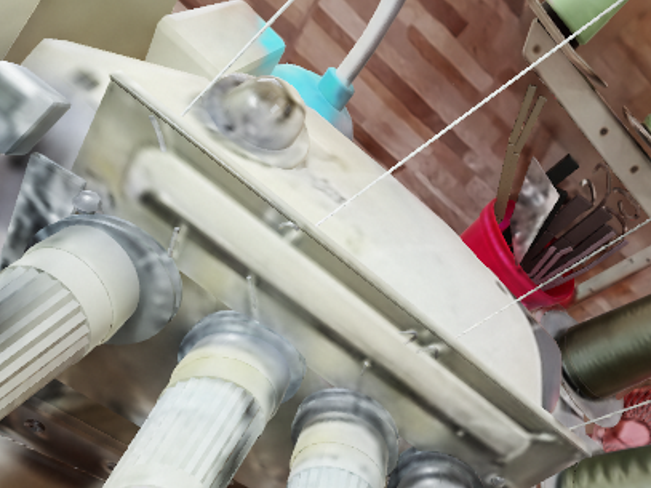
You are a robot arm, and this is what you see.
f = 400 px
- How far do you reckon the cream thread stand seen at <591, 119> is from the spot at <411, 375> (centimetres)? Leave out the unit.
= 32.0
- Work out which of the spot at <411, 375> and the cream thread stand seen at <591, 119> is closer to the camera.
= spot at <411, 375>
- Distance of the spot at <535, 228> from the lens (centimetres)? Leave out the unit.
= 27.4
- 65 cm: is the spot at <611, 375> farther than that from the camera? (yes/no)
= no
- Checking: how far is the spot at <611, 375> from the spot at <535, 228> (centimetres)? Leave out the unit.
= 15.5
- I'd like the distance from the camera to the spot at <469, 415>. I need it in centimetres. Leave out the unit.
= 9.7
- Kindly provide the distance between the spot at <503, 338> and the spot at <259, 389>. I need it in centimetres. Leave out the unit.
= 9.0
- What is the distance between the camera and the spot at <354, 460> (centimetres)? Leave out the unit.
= 8.9
